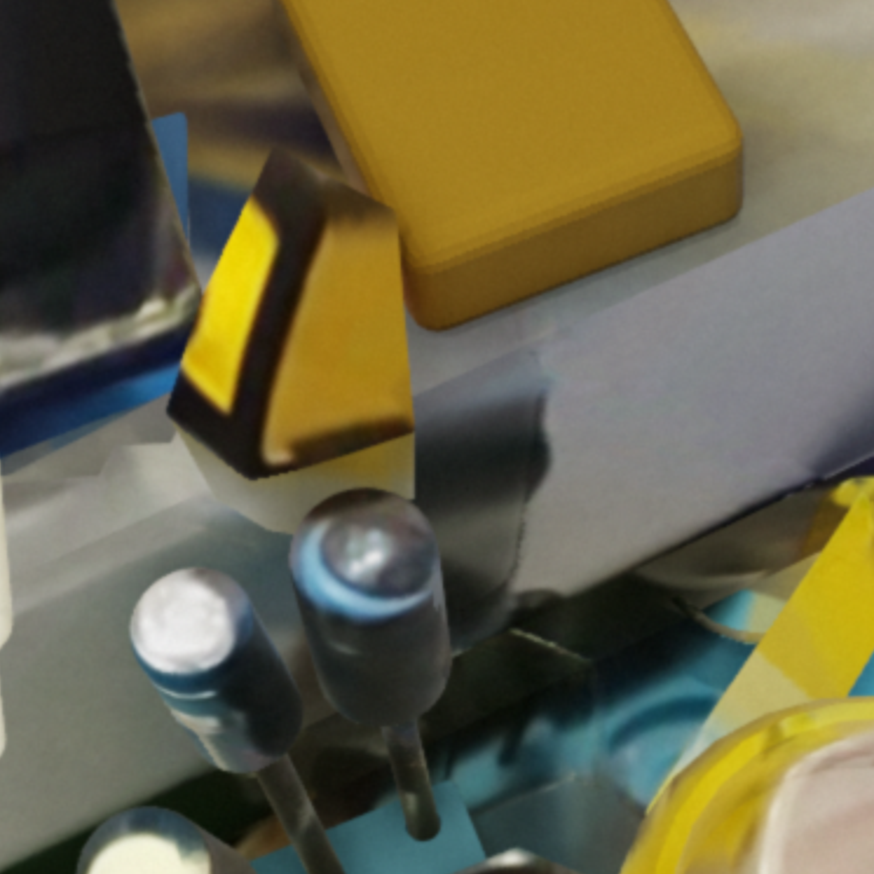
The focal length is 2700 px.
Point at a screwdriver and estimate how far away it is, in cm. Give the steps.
Pixel: (205, 624)
Endpoints: (205, 759), (301, 706)
Size in the image = √((301 - 205)² + (759 - 706)²) = 110 px
True size ≈ 1.6 cm
Distance from the camera = focal length × true size / size in the image = 2700 × 1.6 / 110 = 39.3 cm
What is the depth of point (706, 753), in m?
0.45
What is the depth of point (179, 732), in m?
0.46
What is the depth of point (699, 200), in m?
0.43
